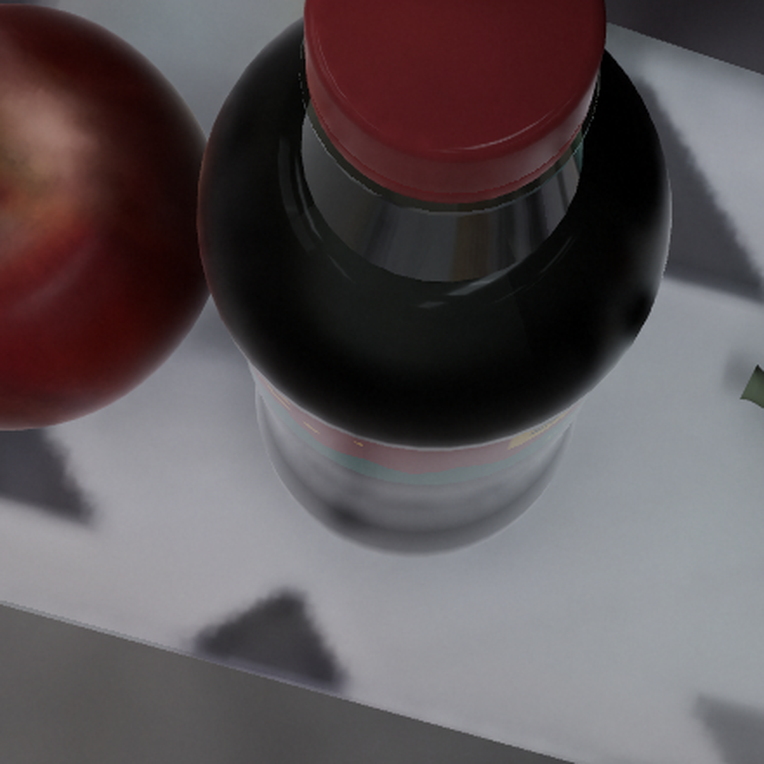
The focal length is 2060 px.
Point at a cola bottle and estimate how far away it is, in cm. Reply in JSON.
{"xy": [339, 301], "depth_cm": 25.1}
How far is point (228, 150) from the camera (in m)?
0.262
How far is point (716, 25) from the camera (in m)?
0.425
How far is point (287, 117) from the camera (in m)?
0.253
